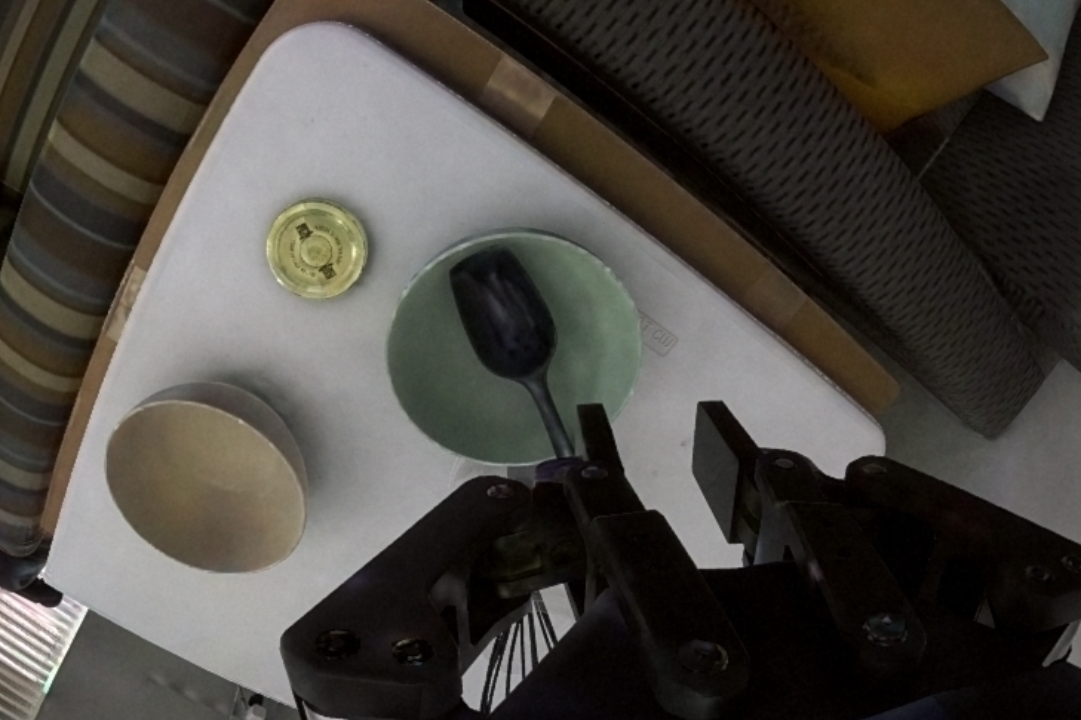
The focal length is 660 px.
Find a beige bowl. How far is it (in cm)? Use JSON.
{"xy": [217, 485], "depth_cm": 46.7}
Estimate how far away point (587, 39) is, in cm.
43.5
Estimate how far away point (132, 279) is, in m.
0.44
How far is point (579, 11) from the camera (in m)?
0.42
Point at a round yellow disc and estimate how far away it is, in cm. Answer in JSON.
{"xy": [329, 246], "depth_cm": 40.0}
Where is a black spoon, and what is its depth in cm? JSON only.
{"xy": [487, 305], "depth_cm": 41.8}
